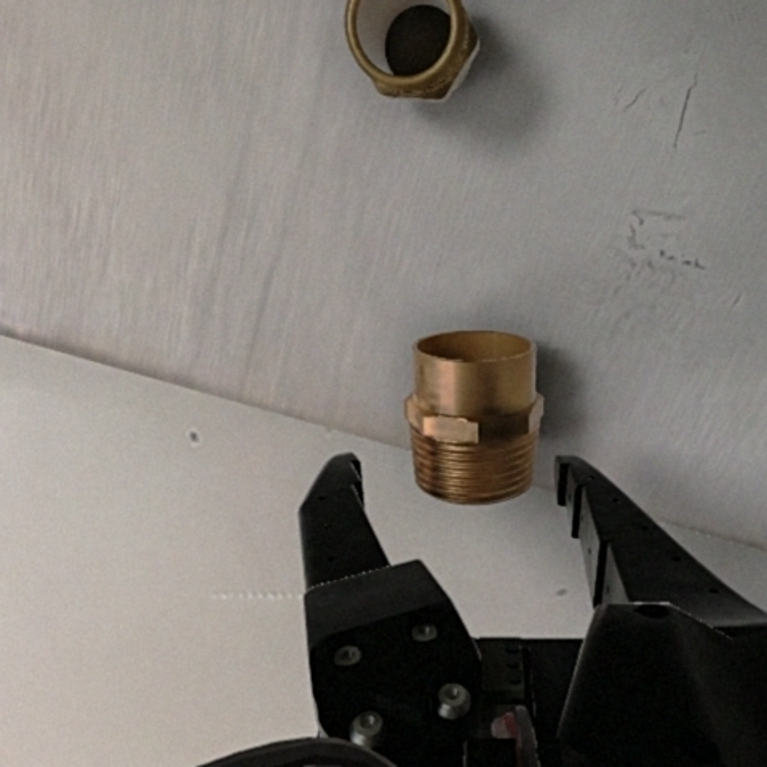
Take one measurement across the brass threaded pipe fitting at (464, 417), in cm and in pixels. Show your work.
Actual span ≈ 3.3 cm
Edges: (406, 417), (540, 417)
Span in the image = 540 - 406 = 134 px
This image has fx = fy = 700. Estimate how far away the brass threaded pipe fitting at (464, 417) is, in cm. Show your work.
Distance from the camera = focal length · actual span / span in the image = 700 · 3.3 / 134 = 17.2 cm
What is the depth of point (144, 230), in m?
0.189
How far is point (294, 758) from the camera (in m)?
0.041
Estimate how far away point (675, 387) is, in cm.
19.2
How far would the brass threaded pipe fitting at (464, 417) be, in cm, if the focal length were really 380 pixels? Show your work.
Distance from the camera = focal length · actual span / span in the image = 380 · 3.3 / 134 = 9.4 cm
